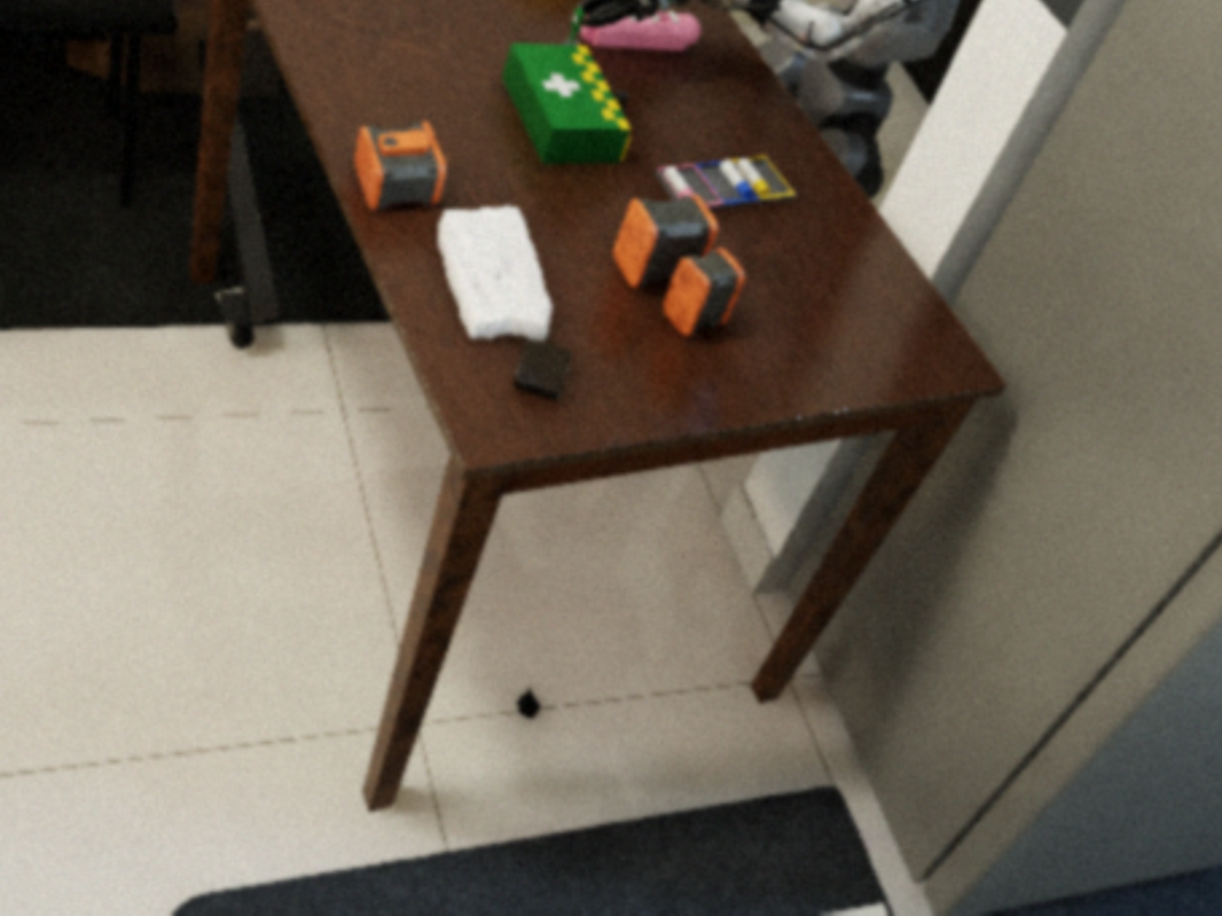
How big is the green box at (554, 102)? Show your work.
Physical size ≈ 15.1 cm
Edge pixels: (513, 102), (627, 102)
Apparent size = 627 - 513 = 114 px
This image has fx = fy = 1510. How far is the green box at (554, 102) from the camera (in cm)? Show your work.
Depth = focal length · physical size / apparent size = 1510 · 15.1 / 114 = 200.0 cm
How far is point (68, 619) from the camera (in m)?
2.130
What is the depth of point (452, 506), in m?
1.624
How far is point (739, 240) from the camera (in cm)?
192.4
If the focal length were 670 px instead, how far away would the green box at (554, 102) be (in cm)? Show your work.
Depth = focal length · physical size / apparent size = 670 · 15.1 / 114 = 88.7 cm
